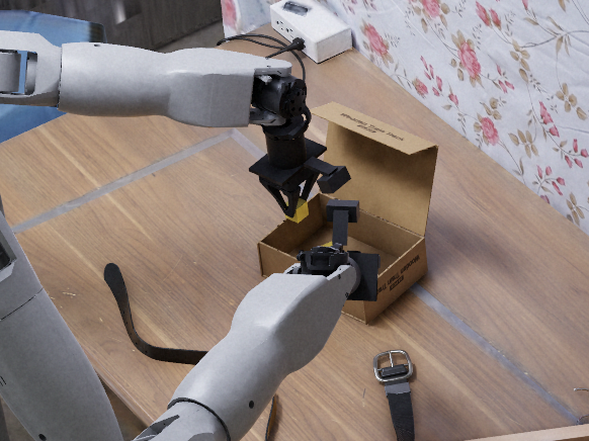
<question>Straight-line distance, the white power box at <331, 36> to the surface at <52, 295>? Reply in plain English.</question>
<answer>The Euclidean distance from the white power box at <331, 36> to the surface at <52, 295> measures 70 cm.</answer>
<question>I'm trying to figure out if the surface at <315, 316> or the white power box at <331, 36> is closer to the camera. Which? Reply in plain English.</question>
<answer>Between the surface at <315, 316> and the white power box at <331, 36>, the one more in the foreground is the surface at <315, 316>.</answer>
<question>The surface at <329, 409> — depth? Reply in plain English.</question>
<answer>The surface at <329, 409> has a depth from the camera of 426 cm.</answer>
